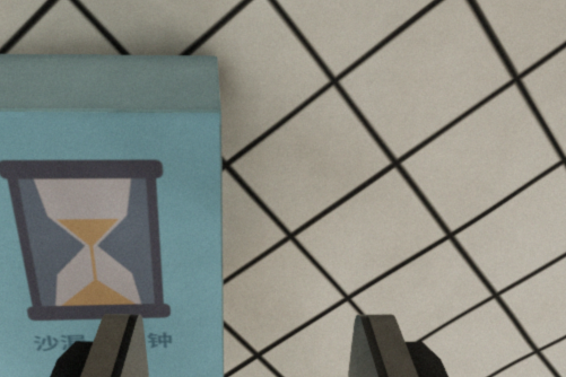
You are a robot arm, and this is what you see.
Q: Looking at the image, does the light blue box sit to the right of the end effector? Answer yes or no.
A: No.
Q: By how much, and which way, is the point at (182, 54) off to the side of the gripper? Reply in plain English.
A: Taken left-right from the claw, the point at (182, 54) is located 2.1 centimeters to the left.
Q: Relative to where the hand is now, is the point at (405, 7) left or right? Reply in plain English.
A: Relative to my fingers, the point at (405, 7) is on my right.
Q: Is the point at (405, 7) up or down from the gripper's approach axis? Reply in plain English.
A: In the gripper frame, pointing straight at the point at (405, 7) requires the gripper to move up.
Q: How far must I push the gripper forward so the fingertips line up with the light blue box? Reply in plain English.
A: The forward distance from the fingertips along the gripper's pointing direction to the light blue box is 4.5 centimeters.
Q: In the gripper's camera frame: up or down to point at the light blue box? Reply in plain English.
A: To point right at the light blue box, the image-frame shift for the gripper is up.
